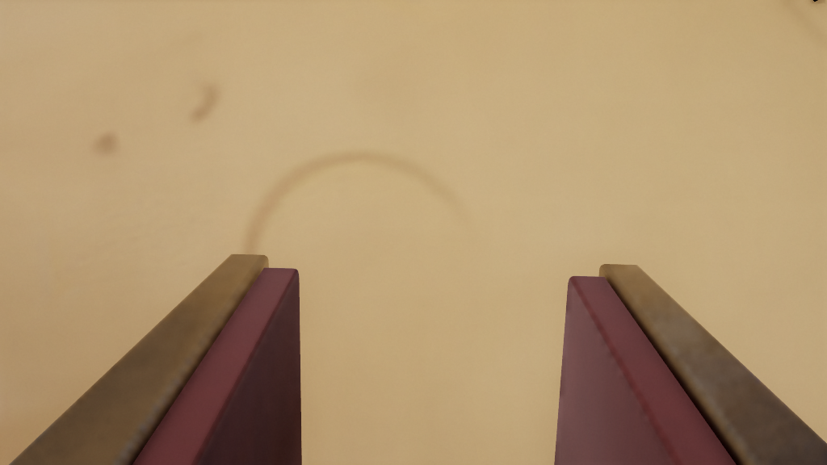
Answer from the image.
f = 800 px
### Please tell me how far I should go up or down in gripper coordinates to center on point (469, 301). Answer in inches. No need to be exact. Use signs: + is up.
-1

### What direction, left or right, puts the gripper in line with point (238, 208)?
left

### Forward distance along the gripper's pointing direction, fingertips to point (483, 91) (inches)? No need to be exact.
4

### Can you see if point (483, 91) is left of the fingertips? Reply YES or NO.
NO.

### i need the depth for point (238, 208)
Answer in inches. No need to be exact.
7

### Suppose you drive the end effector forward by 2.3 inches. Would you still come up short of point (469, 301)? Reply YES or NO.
YES.

